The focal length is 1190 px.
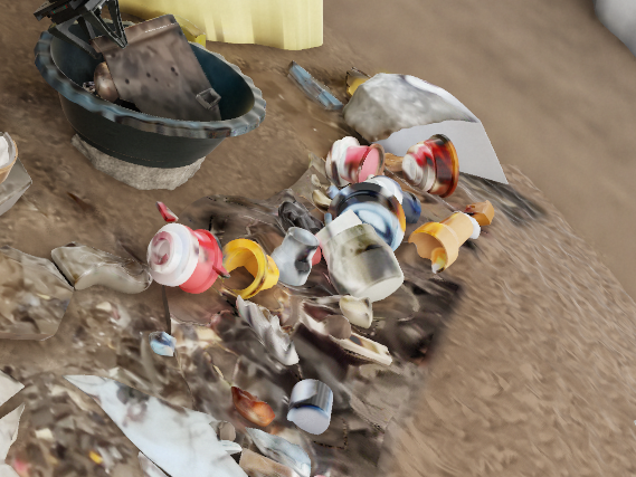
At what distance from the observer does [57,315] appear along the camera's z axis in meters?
1.323

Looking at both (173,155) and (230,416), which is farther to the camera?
(173,155)

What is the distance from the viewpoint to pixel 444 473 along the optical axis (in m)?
1.441

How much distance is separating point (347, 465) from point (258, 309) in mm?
221

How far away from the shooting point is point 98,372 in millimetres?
1327

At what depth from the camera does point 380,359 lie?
1530mm

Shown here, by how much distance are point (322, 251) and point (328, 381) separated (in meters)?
0.247

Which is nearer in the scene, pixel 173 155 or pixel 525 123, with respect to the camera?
pixel 173 155

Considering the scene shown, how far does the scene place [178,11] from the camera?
1.909 meters

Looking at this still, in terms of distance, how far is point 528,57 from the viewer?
2.827 metres

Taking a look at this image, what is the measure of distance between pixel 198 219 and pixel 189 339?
0.253 meters

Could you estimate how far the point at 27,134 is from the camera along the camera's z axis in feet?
5.140

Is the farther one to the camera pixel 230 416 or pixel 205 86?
pixel 205 86

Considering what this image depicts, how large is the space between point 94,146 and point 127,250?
0.548ft

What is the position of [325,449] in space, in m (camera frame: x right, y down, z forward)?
(0.009, 0.245, 1.384)

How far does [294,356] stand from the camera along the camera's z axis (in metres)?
1.446

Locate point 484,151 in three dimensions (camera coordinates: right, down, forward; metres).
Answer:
(0.293, -0.154, 2.120)

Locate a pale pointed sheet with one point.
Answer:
(145, 425)
